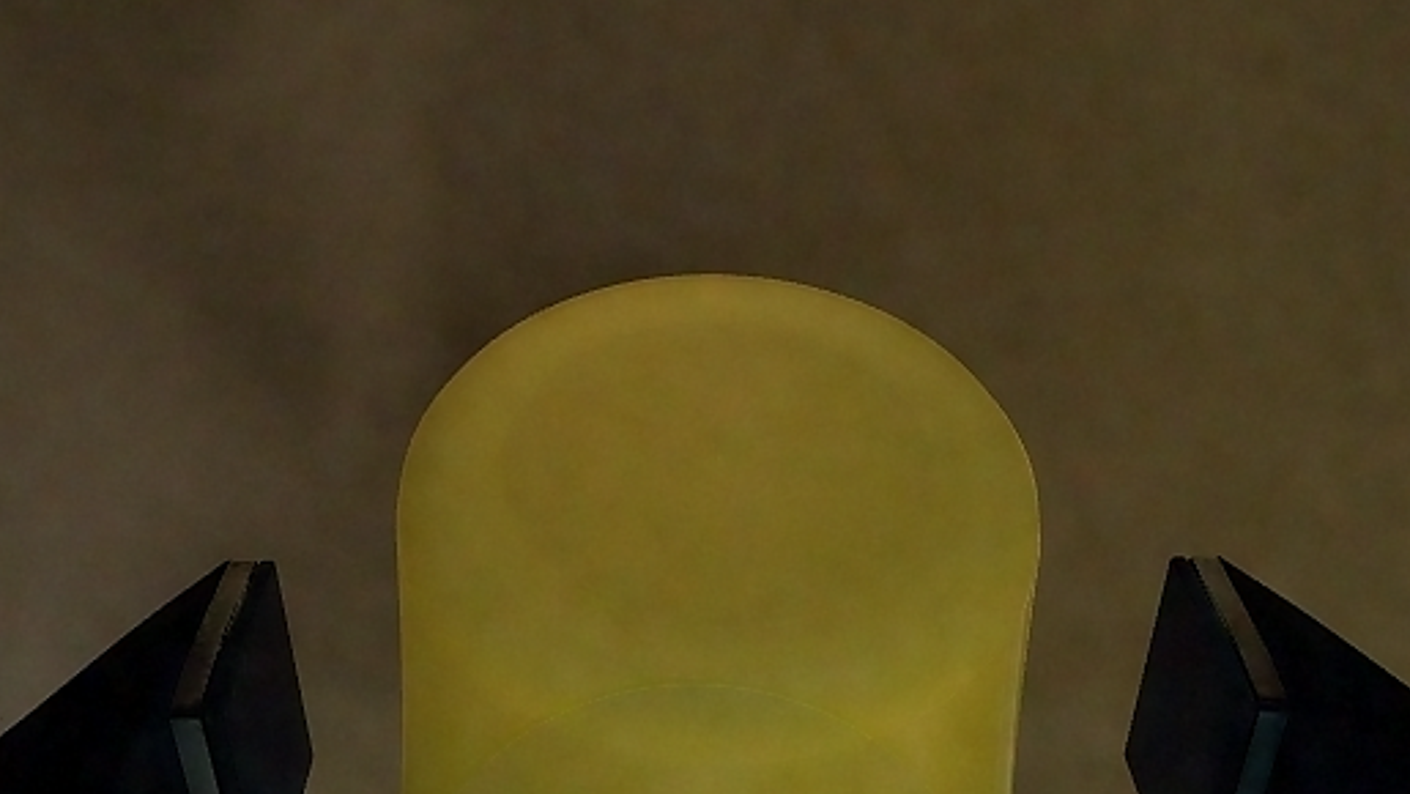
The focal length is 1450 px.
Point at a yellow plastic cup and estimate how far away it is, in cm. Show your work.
Location: (814, 510)
Edge pixels: (402, 726), (1015, 740)
Span in pixels = √((1015 − 402)² + (740 − 726)²) = 613 px
Real span ≈ 5.4 cm
Depth = focal length × real span / span in pixels = 1450 × 5.4 / 613 = 12.8 cm
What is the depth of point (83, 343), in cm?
13.5
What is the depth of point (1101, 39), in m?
0.134
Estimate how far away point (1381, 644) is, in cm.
25.9
